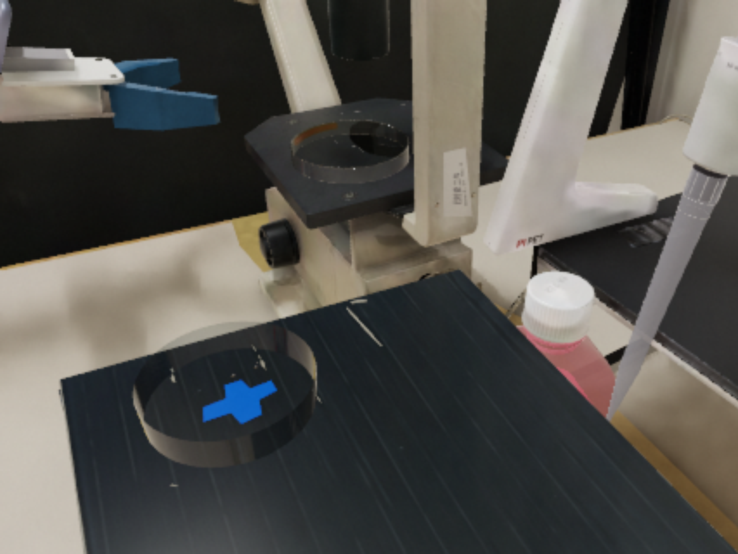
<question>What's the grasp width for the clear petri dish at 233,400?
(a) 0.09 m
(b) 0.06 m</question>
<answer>a</answer>
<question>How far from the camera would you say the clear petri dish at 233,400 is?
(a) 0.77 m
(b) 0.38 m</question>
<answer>b</answer>
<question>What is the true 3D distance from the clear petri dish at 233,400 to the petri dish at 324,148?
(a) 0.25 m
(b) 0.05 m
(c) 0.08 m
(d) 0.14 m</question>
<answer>a</answer>
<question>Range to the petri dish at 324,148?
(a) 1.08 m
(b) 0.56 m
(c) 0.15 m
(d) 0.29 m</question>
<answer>b</answer>
